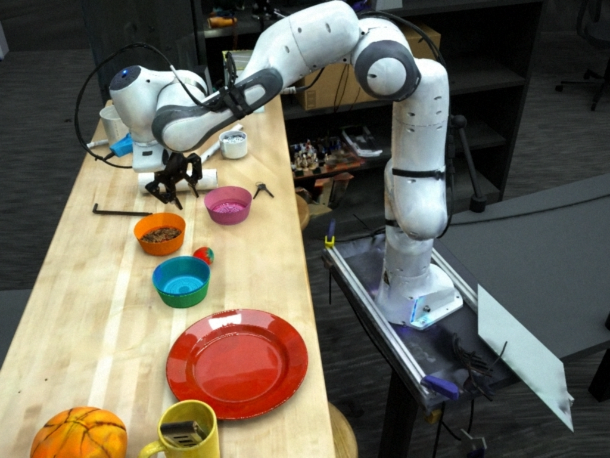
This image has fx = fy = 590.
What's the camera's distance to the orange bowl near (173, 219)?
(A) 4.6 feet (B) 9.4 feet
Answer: (A)
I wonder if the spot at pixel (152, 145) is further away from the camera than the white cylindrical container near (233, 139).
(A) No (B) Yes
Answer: (A)
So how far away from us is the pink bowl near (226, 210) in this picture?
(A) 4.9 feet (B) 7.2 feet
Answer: (A)
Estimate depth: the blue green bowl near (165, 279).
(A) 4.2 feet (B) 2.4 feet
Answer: (A)
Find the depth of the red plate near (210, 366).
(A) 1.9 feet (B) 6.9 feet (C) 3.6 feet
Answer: (C)
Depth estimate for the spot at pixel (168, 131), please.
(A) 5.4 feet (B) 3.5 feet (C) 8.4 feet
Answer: (B)
